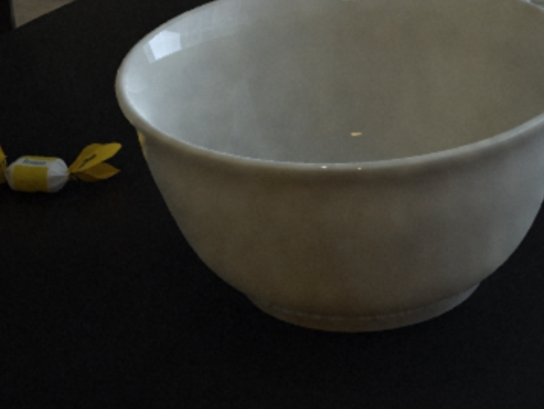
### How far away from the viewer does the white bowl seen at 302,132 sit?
Approximately 760 mm.

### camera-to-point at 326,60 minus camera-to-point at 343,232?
The point at 326,60 is 126 mm farther back.

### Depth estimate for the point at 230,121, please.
746 mm from the camera.

